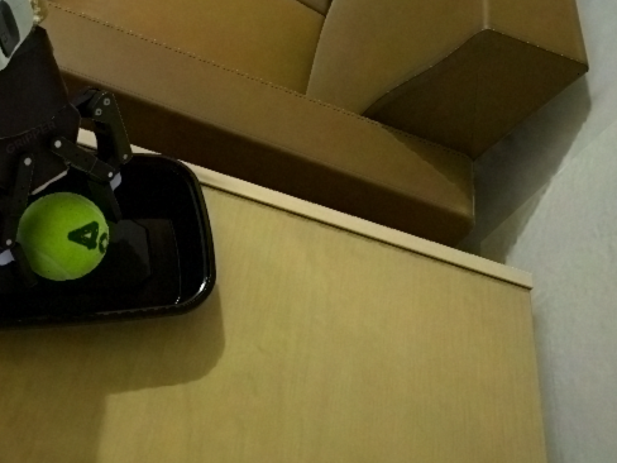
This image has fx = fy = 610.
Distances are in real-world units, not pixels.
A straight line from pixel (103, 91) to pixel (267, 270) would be 20.8 centimeters long.
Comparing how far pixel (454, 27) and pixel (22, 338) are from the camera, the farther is pixel (454, 27).
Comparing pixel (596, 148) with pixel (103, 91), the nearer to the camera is pixel (103, 91).
